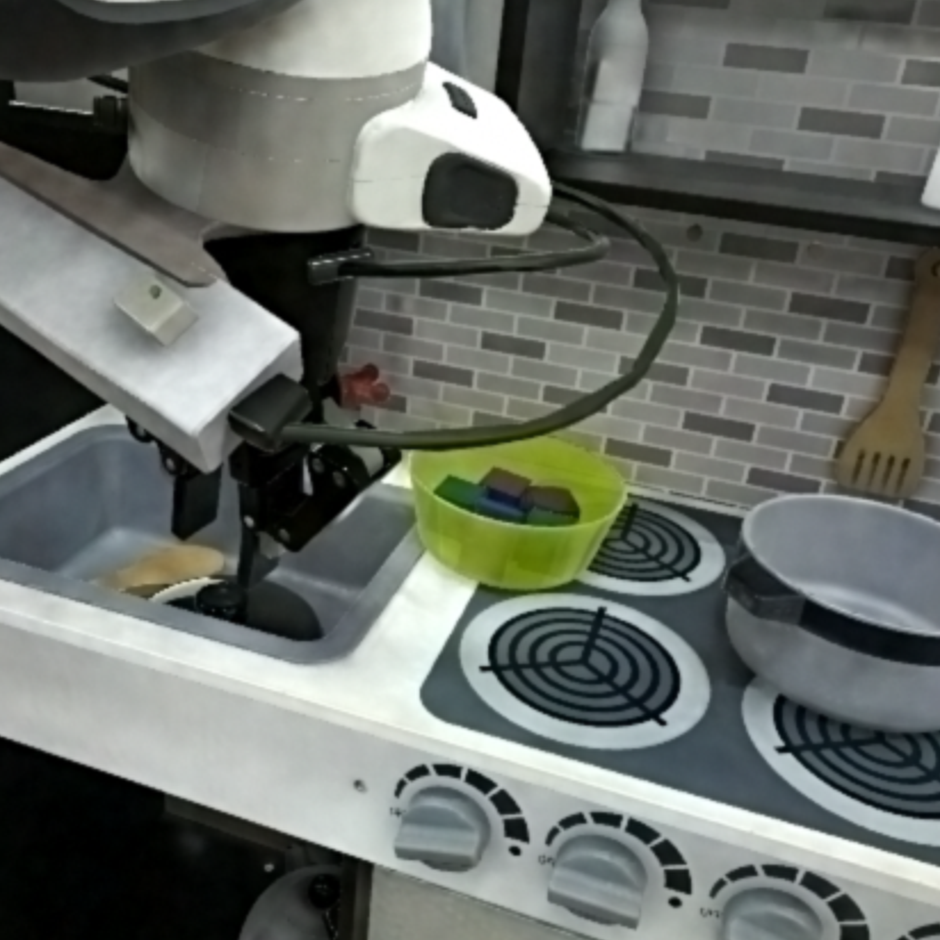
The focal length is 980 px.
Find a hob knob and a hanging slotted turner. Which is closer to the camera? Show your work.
Hob knob: pixel (612, 874), depth ≈ 40.8 cm
Hanging slotted turner: pixel (893, 455), depth ≈ 57.2 cm
Compare the depths: 40.8 < 57.2
Answer: hob knob
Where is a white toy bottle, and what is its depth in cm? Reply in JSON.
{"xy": [596, 128], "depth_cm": 52.9}
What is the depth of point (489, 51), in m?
0.451
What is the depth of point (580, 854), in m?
0.410
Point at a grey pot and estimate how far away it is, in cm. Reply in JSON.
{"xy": [852, 649], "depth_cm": 41.3}
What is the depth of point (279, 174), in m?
0.269
